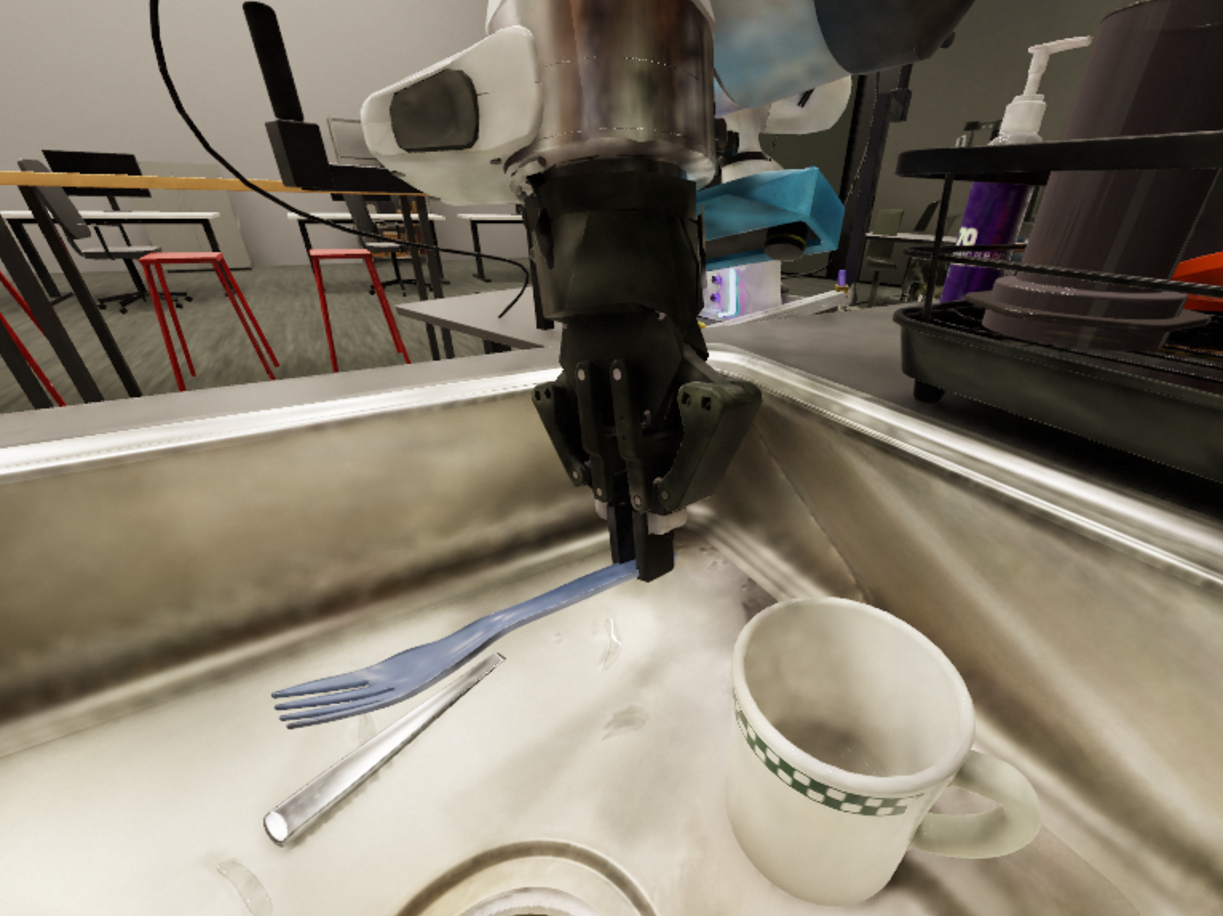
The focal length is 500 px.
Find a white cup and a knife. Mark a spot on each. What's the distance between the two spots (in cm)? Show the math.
White cup: pixel (802, 736), depth ≈ 24.0 cm
Knife: pixel (393, 736), depth ≈ 23.9 cm
Difference in the image plane ≈ 19.4 cm
Depth difference = 24.0 - 23.9 = 0.1 cm
Total distance = √(difference in the image plane² + depth difference²) = √(19.4² + 0.1²) = 19.4 cm
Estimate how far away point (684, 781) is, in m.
0.23
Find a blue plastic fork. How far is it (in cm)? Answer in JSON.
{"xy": [409, 672], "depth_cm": 18.5}
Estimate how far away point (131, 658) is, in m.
0.26
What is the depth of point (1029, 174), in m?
0.32
